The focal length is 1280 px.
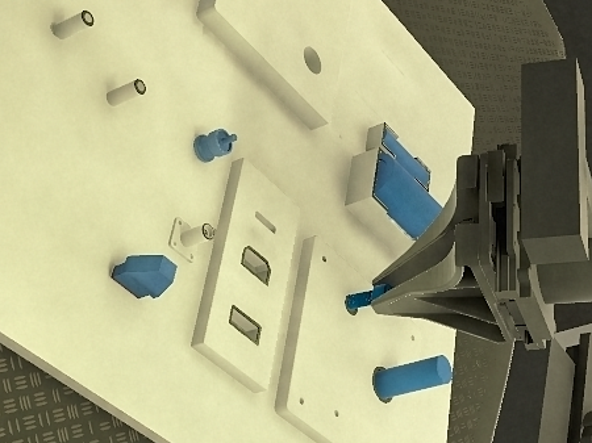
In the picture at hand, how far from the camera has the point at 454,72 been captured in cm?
95.0

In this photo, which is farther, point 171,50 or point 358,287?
point 358,287

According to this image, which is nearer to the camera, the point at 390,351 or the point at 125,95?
the point at 125,95

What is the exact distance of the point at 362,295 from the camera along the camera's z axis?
2.342 ft

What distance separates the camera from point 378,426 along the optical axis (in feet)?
2.328

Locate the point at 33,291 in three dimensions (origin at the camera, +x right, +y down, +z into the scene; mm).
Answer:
(-111, 30, 545)

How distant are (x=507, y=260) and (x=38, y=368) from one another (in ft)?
0.717

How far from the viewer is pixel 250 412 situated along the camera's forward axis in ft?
2.092

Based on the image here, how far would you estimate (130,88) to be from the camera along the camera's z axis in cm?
60.8

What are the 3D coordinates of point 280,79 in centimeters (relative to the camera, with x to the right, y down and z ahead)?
(-0.8, -8.0, 72.3)

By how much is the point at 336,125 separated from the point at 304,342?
0.161 metres

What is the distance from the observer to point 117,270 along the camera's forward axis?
58.5 centimetres

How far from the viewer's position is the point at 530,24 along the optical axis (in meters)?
1.093

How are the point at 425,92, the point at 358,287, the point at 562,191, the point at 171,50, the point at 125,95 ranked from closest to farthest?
the point at 562,191
the point at 125,95
the point at 171,50
the point at 358,287
the point at 425,92

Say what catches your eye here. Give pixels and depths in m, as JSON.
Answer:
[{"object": "small blue block", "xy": [145, 267], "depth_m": 0.575}, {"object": "blue peg", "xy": [386, 380], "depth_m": 0.715}]

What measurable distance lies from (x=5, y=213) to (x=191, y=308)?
11.5 cm

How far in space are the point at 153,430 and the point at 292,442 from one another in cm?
10.3

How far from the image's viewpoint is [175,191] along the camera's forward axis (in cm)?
63.9
